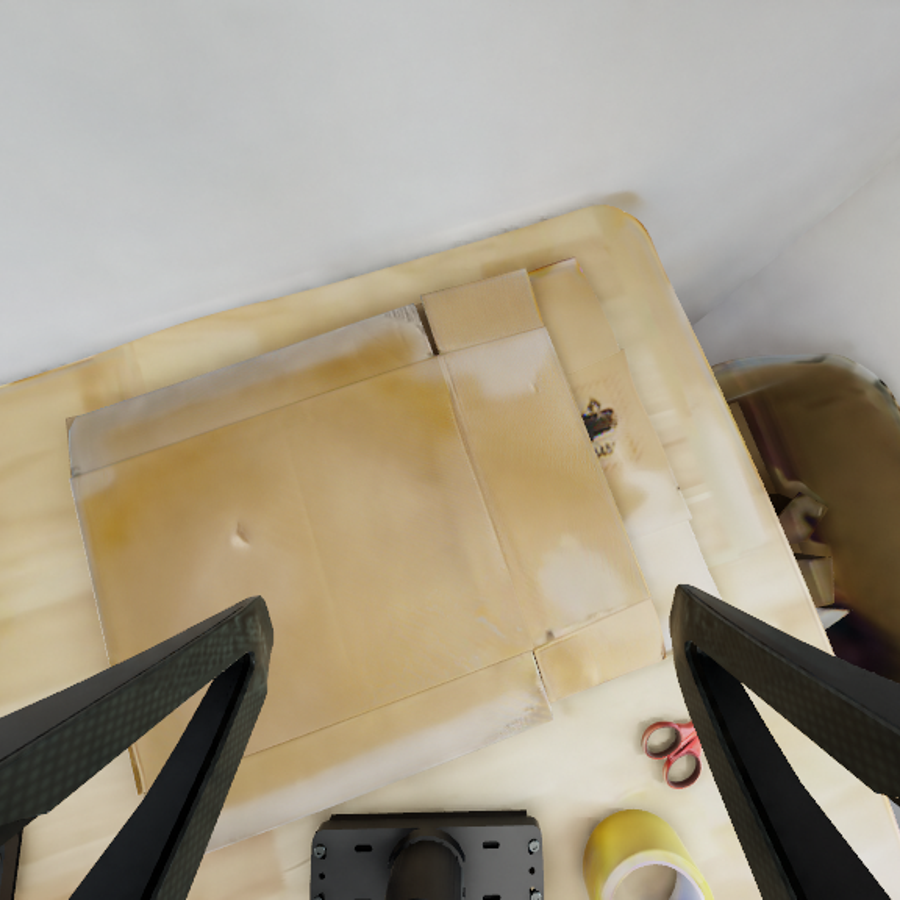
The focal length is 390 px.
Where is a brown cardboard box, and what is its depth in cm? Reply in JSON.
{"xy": [397, 546], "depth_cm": 35.1}
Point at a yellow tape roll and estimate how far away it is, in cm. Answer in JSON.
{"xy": [630, 849], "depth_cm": 32.5}
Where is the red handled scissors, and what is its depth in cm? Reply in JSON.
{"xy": [685, 735], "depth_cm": 36.7}
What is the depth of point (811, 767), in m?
0.37
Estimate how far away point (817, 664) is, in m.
0.06
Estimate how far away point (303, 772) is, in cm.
32.9
